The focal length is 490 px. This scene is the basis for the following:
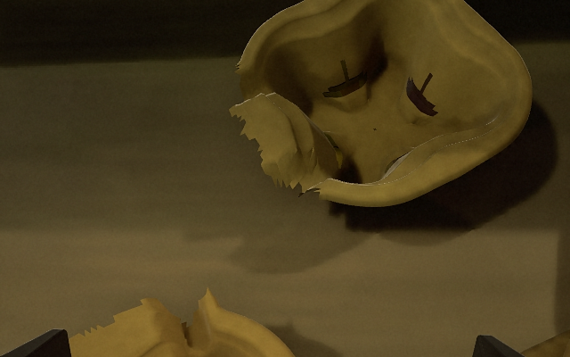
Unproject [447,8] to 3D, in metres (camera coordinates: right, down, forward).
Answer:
(0.072, -0.075, 0.218)

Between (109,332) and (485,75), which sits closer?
(109,332)

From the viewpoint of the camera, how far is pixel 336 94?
0.805 feet

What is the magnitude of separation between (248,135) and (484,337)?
0.119m

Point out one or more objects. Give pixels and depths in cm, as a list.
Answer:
- tan single cup holder (296, 116): 20.1 cm

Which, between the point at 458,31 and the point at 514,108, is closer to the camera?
the point at 514,108

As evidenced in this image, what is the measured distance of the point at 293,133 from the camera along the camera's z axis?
193 millimetres

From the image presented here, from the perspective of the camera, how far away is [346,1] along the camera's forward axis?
227 mm

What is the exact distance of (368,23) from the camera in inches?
9.24

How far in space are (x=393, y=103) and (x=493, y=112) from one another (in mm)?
55

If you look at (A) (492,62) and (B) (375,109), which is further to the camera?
(B) (375,109)

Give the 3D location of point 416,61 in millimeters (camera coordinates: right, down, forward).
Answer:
(63, -56, 236)

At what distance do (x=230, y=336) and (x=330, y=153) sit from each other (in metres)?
0.092

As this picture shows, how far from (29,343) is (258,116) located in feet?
0.402

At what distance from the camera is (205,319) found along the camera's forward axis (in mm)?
169

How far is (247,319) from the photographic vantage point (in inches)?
6.36

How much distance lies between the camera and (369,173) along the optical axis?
9.04 inches

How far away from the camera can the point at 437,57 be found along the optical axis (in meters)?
0.220
